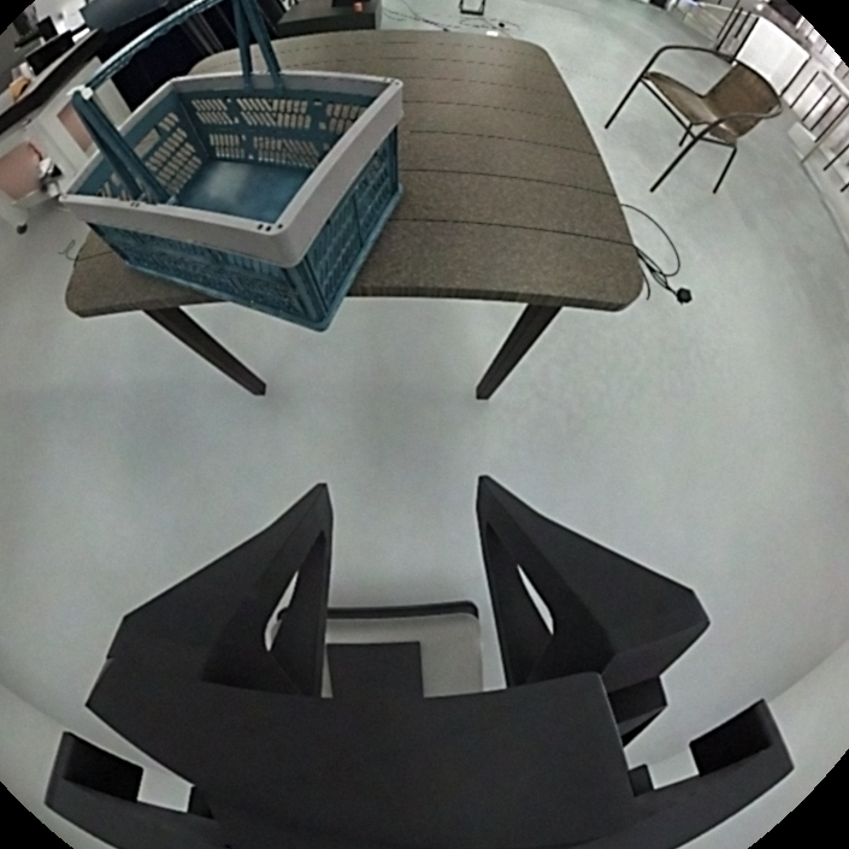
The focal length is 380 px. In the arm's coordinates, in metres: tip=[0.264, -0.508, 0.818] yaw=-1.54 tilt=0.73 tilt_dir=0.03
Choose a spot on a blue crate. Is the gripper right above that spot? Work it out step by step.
Blue crate: at (259, 245)
Spot straight below the gripper: (405, 495)
Offset right in the image: about -0.086 m
Offset up in the image: about 0.157 m
Image right, in the arm's axes = (cos(yaw), sin(yaw)) = (cos(-1.54), sin(-1.54)) = (0.031, -1.000)
Image up, in the arm's axes = (-sin(yaw), cos(yaw)) = (1.000, 0.031)
Move = offset right * image right + offset up * image up = -0.086 * (0.031, -1.000) + 0.157 * (1.000, 0.031) = (0.154, 0.091) m
Target = tip + move = (0.264, -0.508) + (0.154, 0.091) = (0.418, -0.417) m
Length of the move = sqrt(0.154^2 + 0.091^2) = 0.179 m
Lined up (within 0.02 m)? 0.179 >= 0.02, so no
